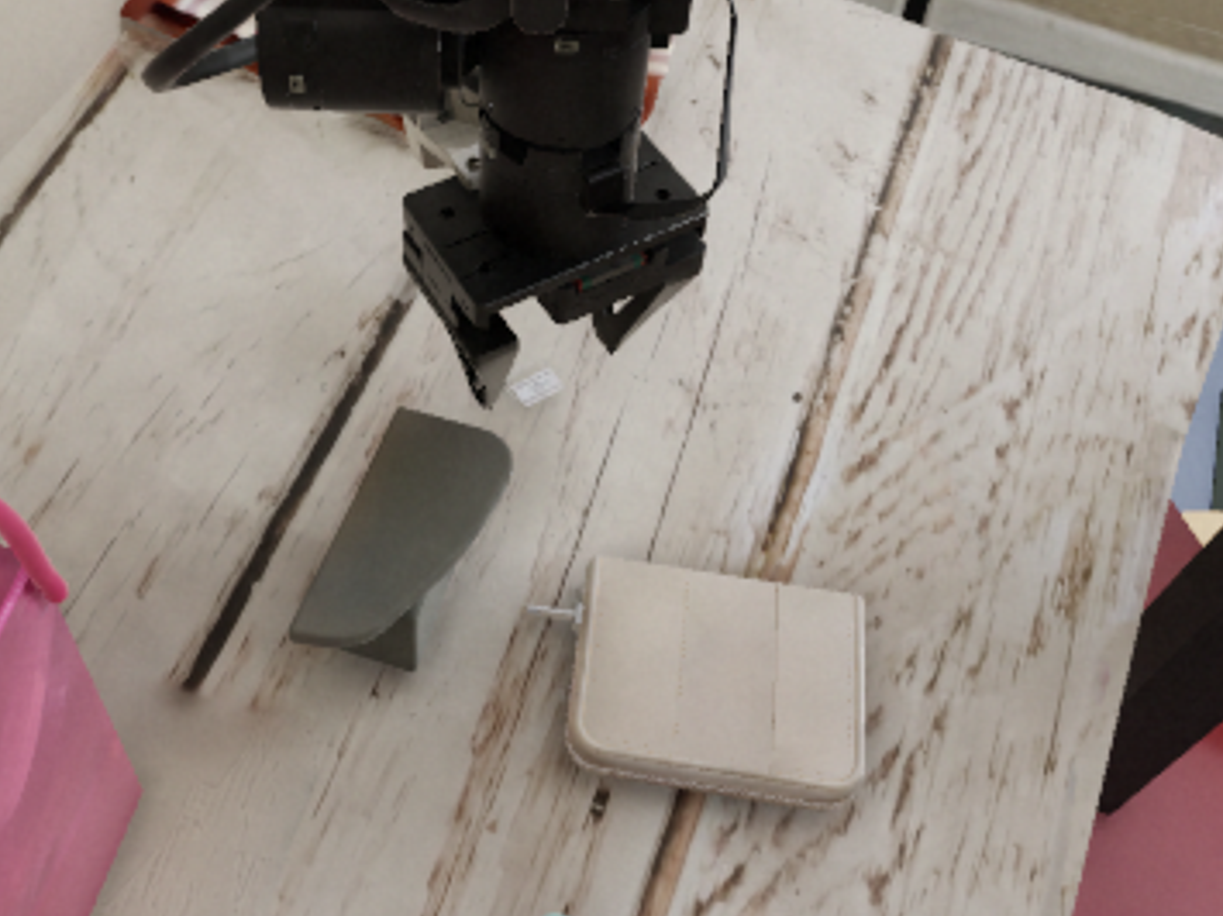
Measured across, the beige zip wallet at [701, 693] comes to 11.3 centimetres.
